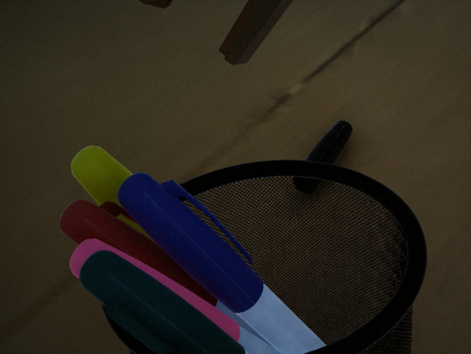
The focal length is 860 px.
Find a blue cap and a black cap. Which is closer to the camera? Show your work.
Blue cap: pixel (178, 225), depth ≈ 22.9 cm
Black cap: pixel (332, 139), depth ≈ 44.4 cm
Compare the depths: 22.9 < 44.4
Closer: blue cap
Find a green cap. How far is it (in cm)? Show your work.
Location: (128, 304)
Edge pixels: (139, 340), (175, 293)
Size in the image = √((175 − 139)² + (340 − 293)²) = 59 px
Physical size ≈ 1.5 cm
Distance from the camera = focal length × physical size ÷ size in the image = 860 × 1.5 ÷ 59 = 21.9 cm
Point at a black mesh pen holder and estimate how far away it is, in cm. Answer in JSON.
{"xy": [397, 318], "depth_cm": 21.9}
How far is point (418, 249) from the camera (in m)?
0.237
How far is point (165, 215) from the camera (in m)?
0.226
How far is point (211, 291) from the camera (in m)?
0.246
